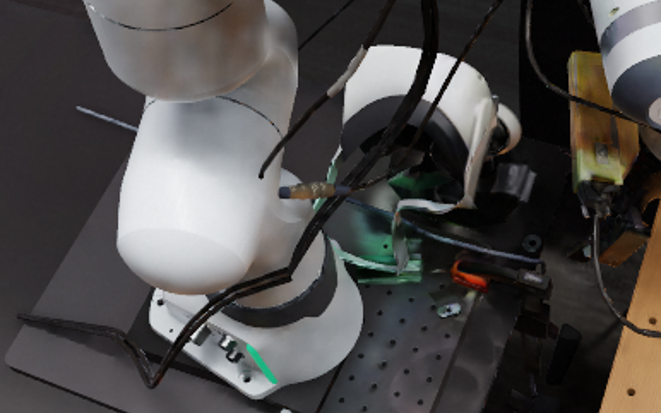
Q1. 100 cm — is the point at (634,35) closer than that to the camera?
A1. Yes.

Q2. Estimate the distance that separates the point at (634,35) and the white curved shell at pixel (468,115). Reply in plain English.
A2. The vector from the point at (634,35) to the white curved shell at pixel (468,115) has a length of 26.0 cm.

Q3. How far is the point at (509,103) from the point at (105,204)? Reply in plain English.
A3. The point at (105,204) lies at a distance from the point at (509,103) of about 122.8 cm.

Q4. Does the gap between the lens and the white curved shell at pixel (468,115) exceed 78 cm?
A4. Yes.

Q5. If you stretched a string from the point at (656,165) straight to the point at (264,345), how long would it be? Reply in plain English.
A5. The 3D distance between the point at (656,165) and the point at (264,345) comes to 39.4 cm.

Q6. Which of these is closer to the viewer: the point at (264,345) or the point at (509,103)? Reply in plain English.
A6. Comparing the point at (264,345) with the point at (509,103), the nearer to the camera is the point at (264,345).

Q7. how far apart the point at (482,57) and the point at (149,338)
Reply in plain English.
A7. The distance of the point at (482,57) from the point at (149,338) is about 142.2 cm.

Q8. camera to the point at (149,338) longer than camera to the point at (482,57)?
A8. No.

